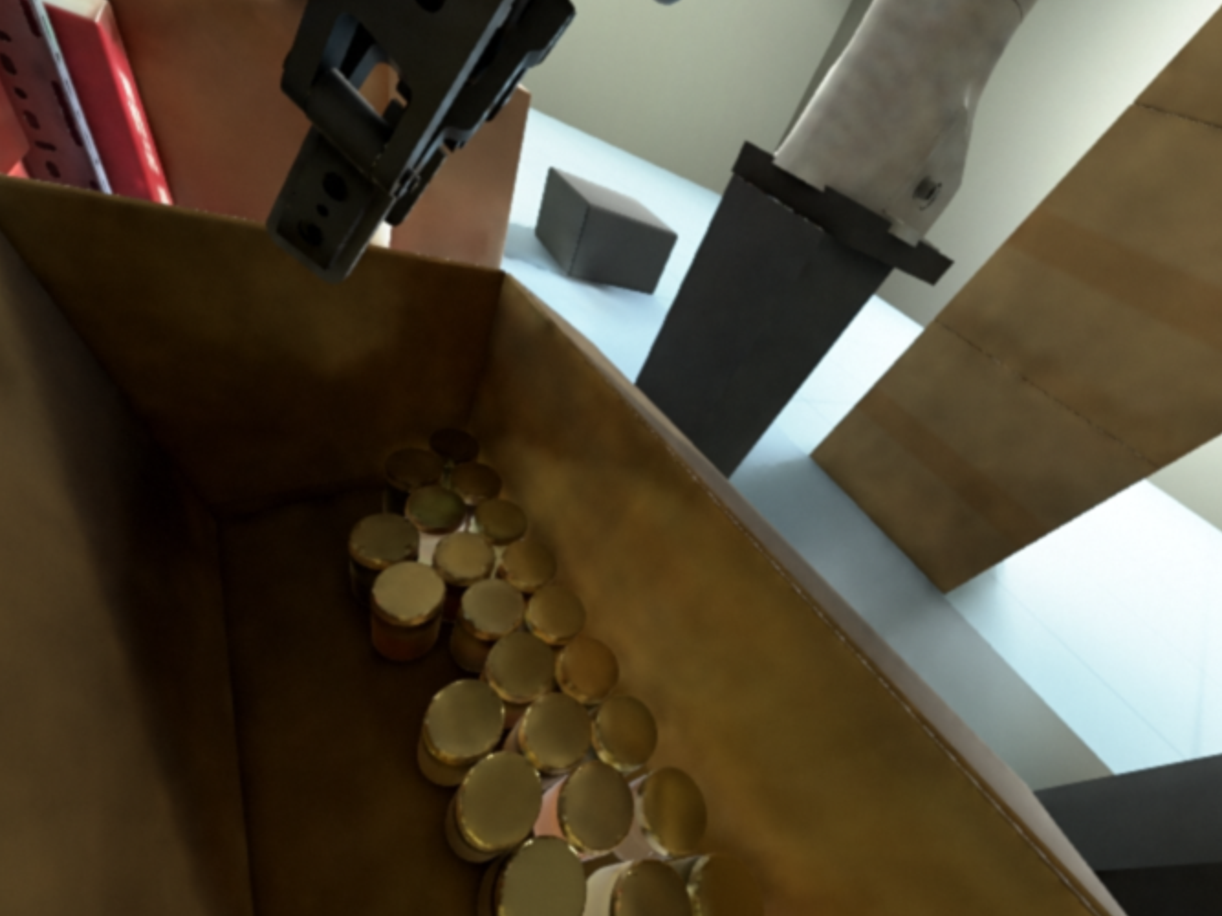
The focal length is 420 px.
width check, the dark crate vs 88 cm: is it wider No
Which has the larger depth value, the dark crate or the carton located at (992, 488)? Between the carton located at (992, 488) and the dark crate, the one that lies farther from the camera is the dark crate.
From this vantage point, how far off is the flat red carton located at (123, 167)? (in cm) No need to be exact. The depth of the flat red carton located at (123, 167) is 45 cm.
